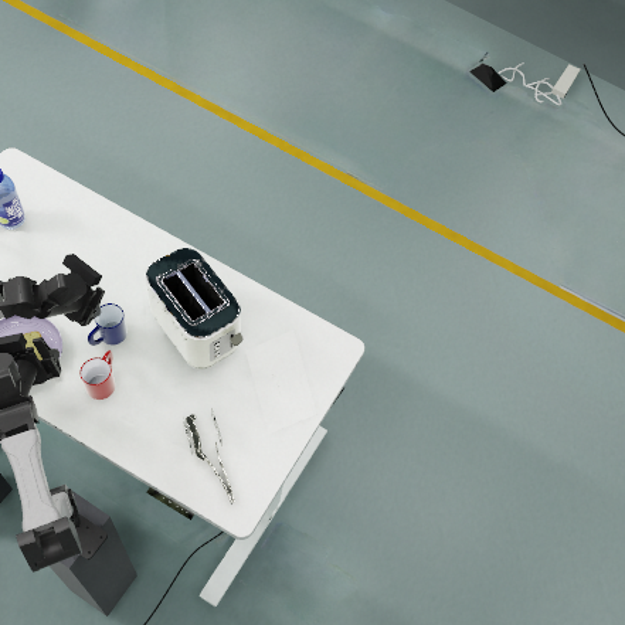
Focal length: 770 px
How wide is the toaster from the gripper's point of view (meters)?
0.30
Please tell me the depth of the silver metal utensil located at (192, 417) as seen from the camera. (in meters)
1.89
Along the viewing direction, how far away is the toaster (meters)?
1.84
